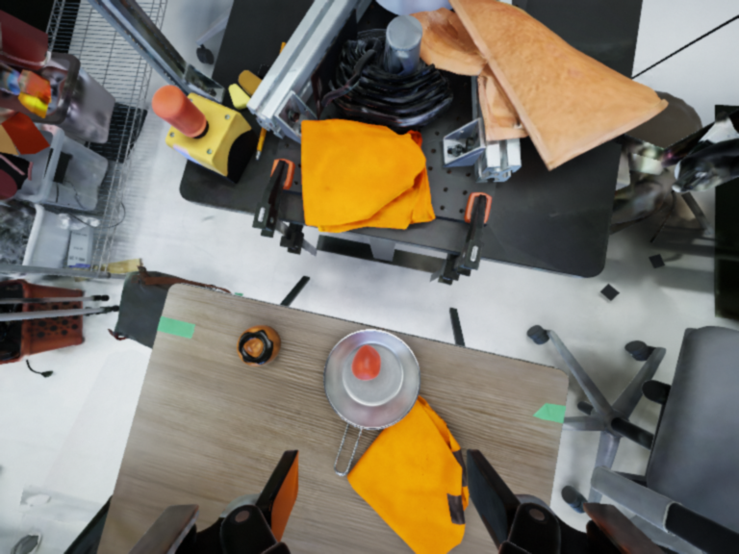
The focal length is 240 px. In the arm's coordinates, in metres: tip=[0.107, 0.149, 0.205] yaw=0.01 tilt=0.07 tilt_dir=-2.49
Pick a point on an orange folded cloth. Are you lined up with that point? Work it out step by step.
Orange folded cloth: pixel (414, 447)
Where the gripper would land: (382, 356)
Offset right in the image ≈ 0.043 m
Offset up in the image ≈ -0.123 m
Image right, in the arm's axes = (cos(yaw), sin(yaw)) = (cos(0.01), sin(0.01)) = (1.000, 0.010)
Image up, in the arm's axes = (-sin(yaw), cos(yaw)) = (-0.010, 1.000)
Move = offset right · image right + offset up · image up = 0.043 · (1.000, 0.010) + (-0.123) · (-0.010, 1.000) = (0.044, -0.123) m
Goal = tip + move = (0.107, 0.149) + (0.044, -0.123) = (0.151, 0.026) m
Distance to move = √(0.044² + (-0.123)²) = 0.131 m
Lined up (within 0.02 m)? 0.131 ≥ 0.02, so no
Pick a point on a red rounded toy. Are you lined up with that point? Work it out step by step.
Red rounded toy: pixel (364, 370)
Where the gripper would land: (382, 356)
Offset right in the image ≈ -0.025 m
Offset up in the image ≈ -0.010 m
Image right, in the arm's axes = (cos(yaw), sin(yaw)) = (cos(0.01), sin(0.01)) = (1.000, 0.010)
Image up, in the arm's axes = (-sin(yaw), cos(yaw)) = (-0.010, 1.000)
Move = offset right · image right + offset up · image up = -0.025 · (1.000, 0.010) + (-0.010) · (-0.010, 1.000) = (-0.025, -0.010) m
Goal = tip + move = (0.107, 0.149) + (-0.025, -0.010) = (0.082, 0.139) m
Distance to move = √((-0.025)² + (-0.010)²) = 0.027 m
Lined up (within 0.02 m)? 0.027 ≥ 0.02, so no
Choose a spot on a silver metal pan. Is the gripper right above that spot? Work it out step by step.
Silver metal pan: pixel (369, 396)
Where the gripper would land: (382, 356)
Offset right in the image ≈ -0.020 m
Offset up in the image ≈ -0.059 m
Image right, in the arm's axes = (cos(yaw), sin(yaw)) = (cos(0.01), sin(0.01)) = (1.000, 0.010)
Image up, in the arm's axes = (-sin(yaw), cos(yaw)) = (-0.010, 1.000)
Move = offset right · image right + offset up · image up = -0.020 · (1.000, 0.010) + (-0.059) · (-0.010, 1.000) = (-0.019, -0.059) m
Goal = tip + move = (0.107, 0.149) + (-0.019, -0.059) = (0.088, 0.090) m
Distance to move = √((-0.019)² + (-0.059)²) = 0.062 m
Lined up (within 0.02 m)? 0.062 ≥ 0.02, so no
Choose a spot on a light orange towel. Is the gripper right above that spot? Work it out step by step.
Light orange towel: pixel (535, 61)
Where the gripper would land: (382, 356)
Offset right in the image ≈ 0.167 m
Offset up in the image ≈ 0.343 m
Image right, in the arm's axes = (cos(yaw), sin(yaw)) = (cos(0.01), sin(0.01)) = (1.000, 0.010)
Image up, in the arm's axes = (-sin(yaw), cos(yaw)) = (-0.010, 1.000)
Move = offset right · image right + offset up · image up = 0.167 · (1.000, 0.010) + 0.343 · (-0.010, 1.000) = (0.164, 0.345) m
Goal = tip + move = (0.107, 0.149) + (0.164, 0.345) = (0.271, 0.494) m
Distance to move = √(0.164² + 0.345²) = 0.382 m
Lined up (within 0.02 m)? 0.382 ≥ 0.02, so no
